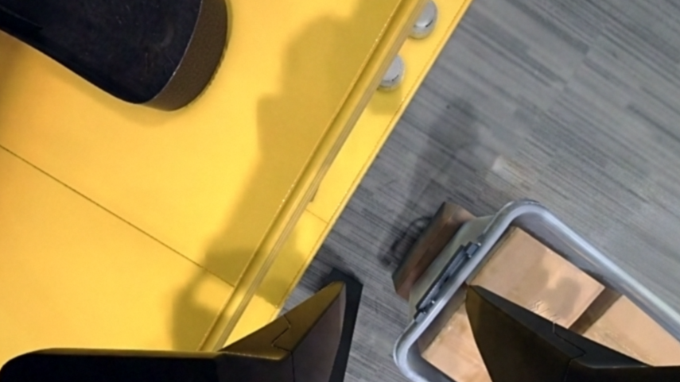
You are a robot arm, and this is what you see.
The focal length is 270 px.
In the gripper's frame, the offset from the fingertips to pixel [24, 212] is 0.401 m left, 0.011 m down and 0.192 m forward.
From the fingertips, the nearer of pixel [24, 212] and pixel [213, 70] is pixel [213, 70].
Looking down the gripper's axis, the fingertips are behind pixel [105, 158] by 0.199 m.
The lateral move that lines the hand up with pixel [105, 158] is 0.302 m left.
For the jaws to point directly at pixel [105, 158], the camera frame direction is up.
